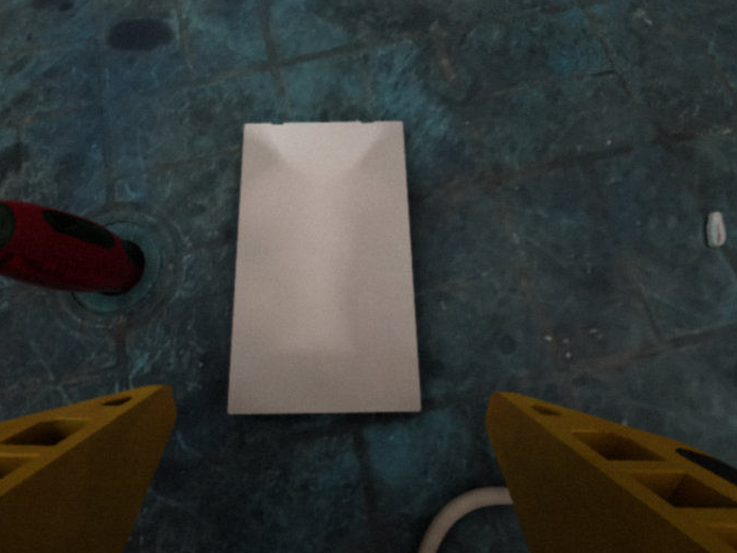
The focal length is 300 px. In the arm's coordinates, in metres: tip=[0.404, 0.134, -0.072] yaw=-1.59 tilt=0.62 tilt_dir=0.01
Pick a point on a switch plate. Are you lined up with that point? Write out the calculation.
Switch plate: pixel (315, 277)
Where the gripper would land if lowered vertically: (330, 388)
Gap right in the image ≈ -0.007 m
Gap up in the image ≈ 0.042 m
Image right, in the arm's axes = (cos(yaw), sin(yaw)) = (cos(-1.59), sin(-1.59)) = (-0.019, -1.000)
Image up, in the arm's axes = (-sin(yaw), cos(yaw)) = (1.000, -0.019)
Move = gap right × image right + gap up × image up = -0.007 × (-0.019, -1.000) + 0.042 × (1.000, -0.019) = (0.042, 0.006) m
New position = tip + move = (0.404, 0.134) + (0.042, 0.006) = (0.446, 0.140) m
Length of the move = √(0.042² + 0.006²) = 0.042 m
Lined up (within 0.02 m)? 0.042 ≥ 0.02, so no
